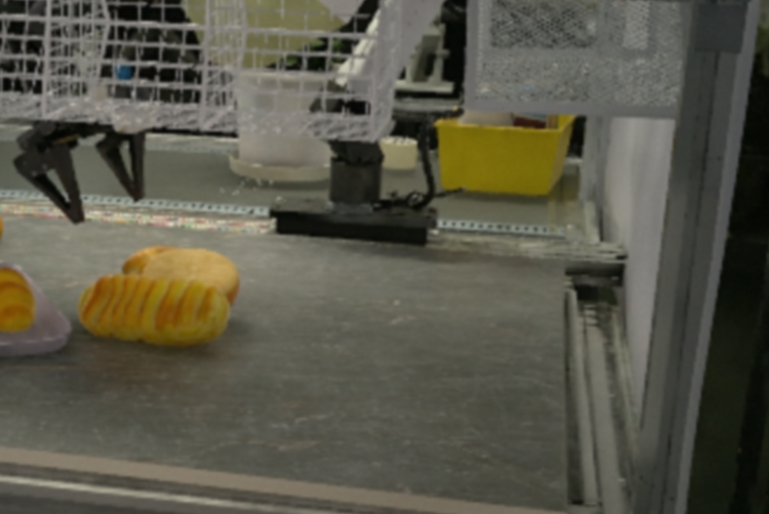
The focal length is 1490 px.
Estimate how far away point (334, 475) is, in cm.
110.1
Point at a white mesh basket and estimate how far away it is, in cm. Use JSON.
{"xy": [659, 111], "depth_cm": 95.7}
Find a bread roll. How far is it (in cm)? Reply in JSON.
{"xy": [1, 299], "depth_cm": 137.7}
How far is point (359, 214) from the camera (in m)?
1.754
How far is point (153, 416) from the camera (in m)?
1.204
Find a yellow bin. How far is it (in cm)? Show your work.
Pixel: (542, 163)
Edges: (505, 126), (506, 191)
Span in pixels = √((506 − 505)² + (191 − 126)²) = 65 px
Physical span ≈ 8.8 cm
Depth = focal length × physical span ÷ span in pixels = 1490 × 8.8 ÷ 65 = 201.7 cm
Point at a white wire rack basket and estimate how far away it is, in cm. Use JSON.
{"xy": [395, 5], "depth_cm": 104.0}
